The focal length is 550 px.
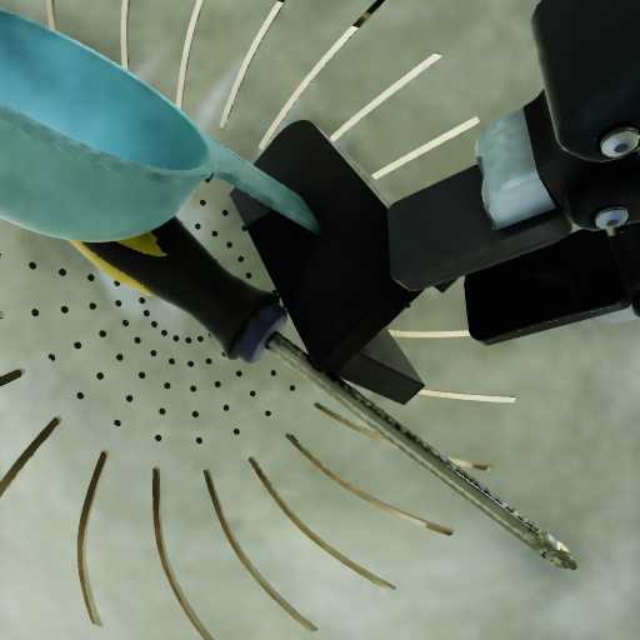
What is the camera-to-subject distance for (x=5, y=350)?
0.567 feet

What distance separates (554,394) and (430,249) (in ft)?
0.347

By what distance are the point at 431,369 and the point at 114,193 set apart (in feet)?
0.513

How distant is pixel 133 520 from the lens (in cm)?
17.5

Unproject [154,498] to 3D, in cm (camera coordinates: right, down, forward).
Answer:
(-6.4, 6.9, 21.5)

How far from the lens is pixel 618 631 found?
5.09 inches

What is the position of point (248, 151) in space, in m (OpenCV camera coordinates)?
(-0.031, -0.072, 0.238)

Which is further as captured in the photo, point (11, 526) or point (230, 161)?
point (230, 161)

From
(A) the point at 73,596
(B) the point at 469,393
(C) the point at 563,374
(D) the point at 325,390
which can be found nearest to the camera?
(A) the point at 73,596

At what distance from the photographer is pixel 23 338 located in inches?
7.08

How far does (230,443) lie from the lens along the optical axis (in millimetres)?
218

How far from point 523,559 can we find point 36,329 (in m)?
0.168

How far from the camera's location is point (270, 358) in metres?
0.240

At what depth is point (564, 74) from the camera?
0.079m

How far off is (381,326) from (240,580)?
8.9 centimetres

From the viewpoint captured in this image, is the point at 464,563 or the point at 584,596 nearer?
the point at 584,596

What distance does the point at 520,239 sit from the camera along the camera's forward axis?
4.19 inches
